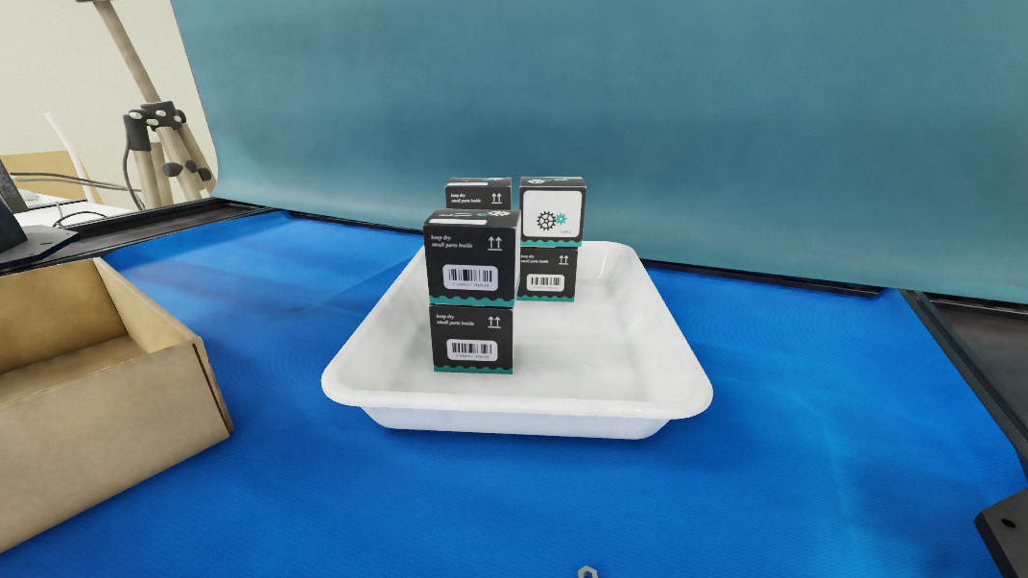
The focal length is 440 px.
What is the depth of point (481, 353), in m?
0.314
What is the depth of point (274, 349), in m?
0.361
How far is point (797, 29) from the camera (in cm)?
39.5
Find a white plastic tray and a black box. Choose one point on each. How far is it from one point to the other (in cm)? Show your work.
White plastic tray: pixel (583, 385), depth ≈ 30.8 cm
Black box: pixel (470, 271), depth ≈ 28.5 cm
Gap in the image plane ≈ 10.9 cm
Depth gap = 30.8 - 28.5 = 2.3 cm
Straight-line distance = √(gap in the image plane² + depth gap²) = √(10.9² + 2.3²) = 11.1 cm
